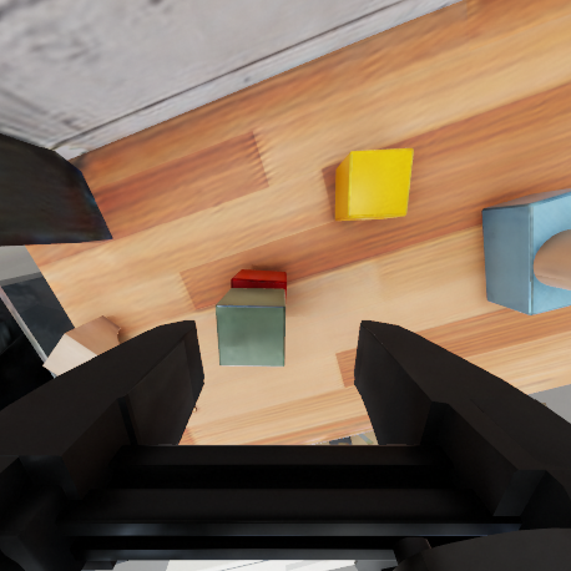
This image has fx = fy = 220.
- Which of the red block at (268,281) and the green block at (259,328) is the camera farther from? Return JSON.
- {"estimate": "red block"}
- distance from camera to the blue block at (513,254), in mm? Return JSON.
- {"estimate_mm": 125}
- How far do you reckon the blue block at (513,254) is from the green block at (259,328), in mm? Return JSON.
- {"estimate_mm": 144}
